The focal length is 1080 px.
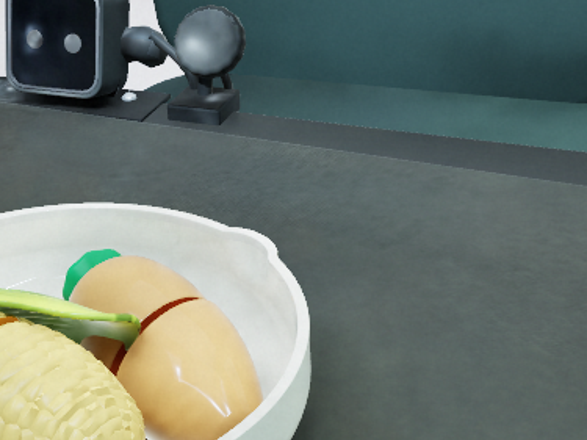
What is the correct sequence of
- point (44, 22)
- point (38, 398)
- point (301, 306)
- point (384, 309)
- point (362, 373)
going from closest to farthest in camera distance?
point (38, 398), point (301, 306), point (362, 373), point (384, 309), point (44, 22)

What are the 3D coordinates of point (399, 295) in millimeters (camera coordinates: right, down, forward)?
(30, 21, 310)

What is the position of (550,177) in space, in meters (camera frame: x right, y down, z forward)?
(0.087, -0.014, 0.374)

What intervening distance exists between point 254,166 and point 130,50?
0.289 feet

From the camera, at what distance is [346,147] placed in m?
0.400

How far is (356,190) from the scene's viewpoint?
0.368 m

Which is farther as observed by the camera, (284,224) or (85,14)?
(85,14)

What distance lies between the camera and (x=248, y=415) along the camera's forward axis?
8.83 inches

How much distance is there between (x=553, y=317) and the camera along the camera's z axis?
0.299 meters

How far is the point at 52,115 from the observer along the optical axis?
1.412 ft

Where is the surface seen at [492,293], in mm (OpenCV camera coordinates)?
(56, 21, 310)

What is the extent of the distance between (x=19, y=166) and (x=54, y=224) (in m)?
0.105

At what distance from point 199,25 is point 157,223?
0.512ft

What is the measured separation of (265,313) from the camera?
0.899 ft

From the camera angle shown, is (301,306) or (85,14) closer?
(301,306)

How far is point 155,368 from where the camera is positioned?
0.230 metres

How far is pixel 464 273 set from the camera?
1.049ft

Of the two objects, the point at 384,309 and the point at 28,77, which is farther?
the point at 28,77

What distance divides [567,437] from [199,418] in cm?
9.0

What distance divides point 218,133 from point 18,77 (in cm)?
9.5

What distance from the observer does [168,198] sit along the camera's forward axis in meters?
0.366

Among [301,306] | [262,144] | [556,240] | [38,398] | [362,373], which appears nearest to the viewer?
[38,398]

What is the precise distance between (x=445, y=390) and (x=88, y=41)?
0.744 ft
